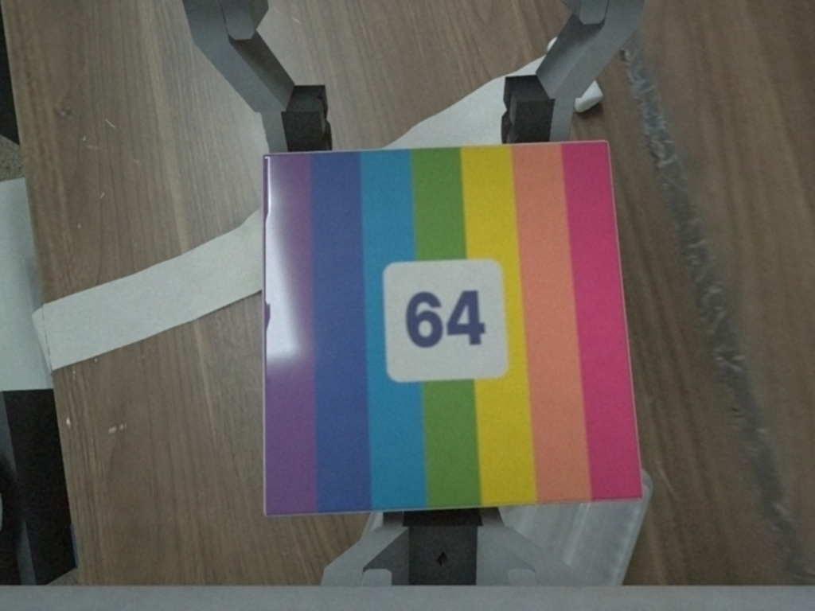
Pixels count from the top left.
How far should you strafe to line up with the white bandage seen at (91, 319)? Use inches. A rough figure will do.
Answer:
Left: 9 in.
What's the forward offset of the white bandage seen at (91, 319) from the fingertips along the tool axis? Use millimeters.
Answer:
250 mm.
